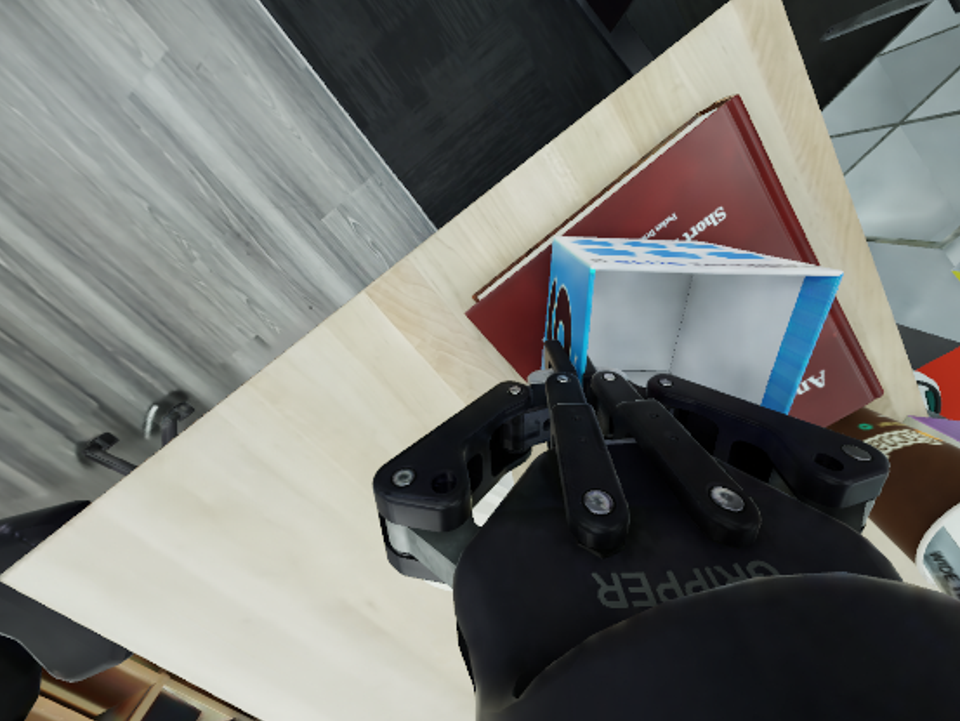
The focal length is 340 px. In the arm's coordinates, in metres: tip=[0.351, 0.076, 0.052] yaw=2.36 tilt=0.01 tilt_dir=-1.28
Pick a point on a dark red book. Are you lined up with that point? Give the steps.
Dark red book: pixel (690, 186)
Where the gripper would land: (544, 320)
Offset right in the picture ≈ 0.084 m
Offset up in the picture ≈ 0.080 m
Picture right, in the arm's axes = (cos(yaw), sin(yaw)) = (cos(2.36), sin(2.36)) = (-0.710, 0.704)
Picture up, in the arm's axes = (-sin(yaw), cos(yaw)) = (-0.704, -0.710)
Move = offset right × picture right + offset up × picture up = 0.084 × (-0.710, 0.704) + 0.080 × (-0.704, -0.710) = (-0.116, 0.002) m
New position = tip + move = (0.351, 0.076) + (-0.116, 0.002) = (0.235, 0.078) m
Distance to move = √((-0.116)² + 0.002²) = 0.116 m
Lined up (within 0.02 m)? 0.116 ≥ 0.02, so no
